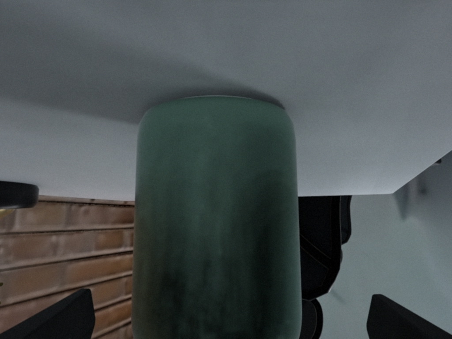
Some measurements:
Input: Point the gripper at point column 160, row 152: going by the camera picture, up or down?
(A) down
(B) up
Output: (B) up
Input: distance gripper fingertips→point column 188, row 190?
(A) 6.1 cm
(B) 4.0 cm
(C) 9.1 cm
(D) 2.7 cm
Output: (B) 4.0 cm
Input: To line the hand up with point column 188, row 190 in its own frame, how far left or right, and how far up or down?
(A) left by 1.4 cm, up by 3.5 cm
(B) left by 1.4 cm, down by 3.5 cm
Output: (A) left by 1.4 cm, up by 3.5 cm
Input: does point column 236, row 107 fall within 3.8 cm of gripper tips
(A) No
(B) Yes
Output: (A) No
